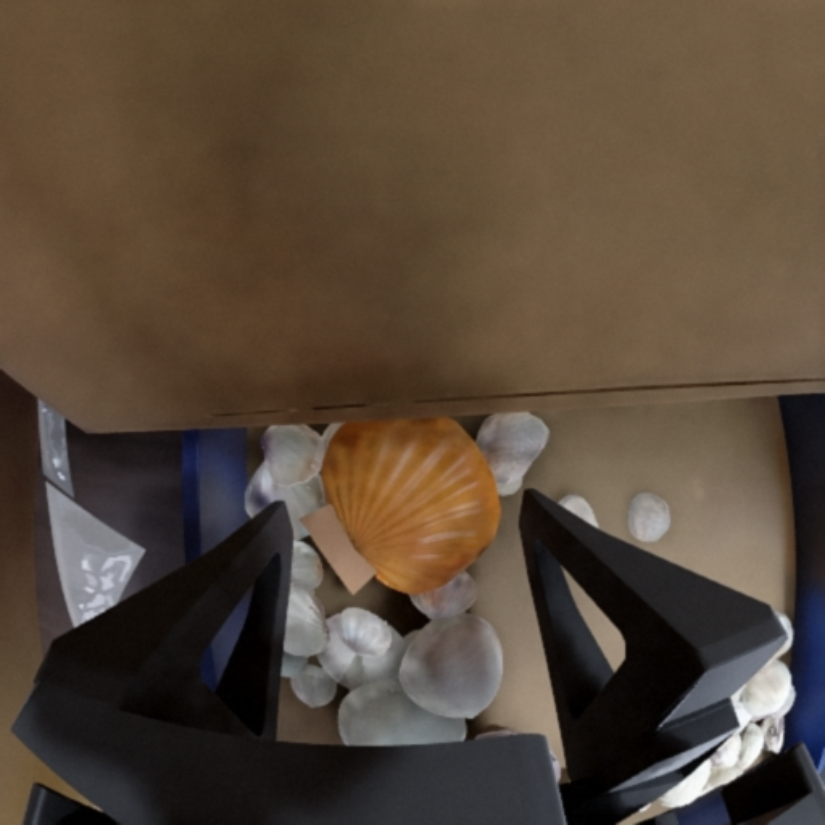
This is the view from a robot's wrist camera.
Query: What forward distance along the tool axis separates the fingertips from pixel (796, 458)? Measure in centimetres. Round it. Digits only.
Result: 2
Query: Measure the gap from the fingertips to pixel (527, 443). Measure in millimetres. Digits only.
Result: 49
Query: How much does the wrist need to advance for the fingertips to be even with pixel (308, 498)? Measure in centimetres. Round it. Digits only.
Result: 2
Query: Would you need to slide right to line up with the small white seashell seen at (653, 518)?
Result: yes
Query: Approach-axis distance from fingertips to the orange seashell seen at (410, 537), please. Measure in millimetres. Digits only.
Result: 6
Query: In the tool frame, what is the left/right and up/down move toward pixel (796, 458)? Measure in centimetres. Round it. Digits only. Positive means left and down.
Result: -19, 1
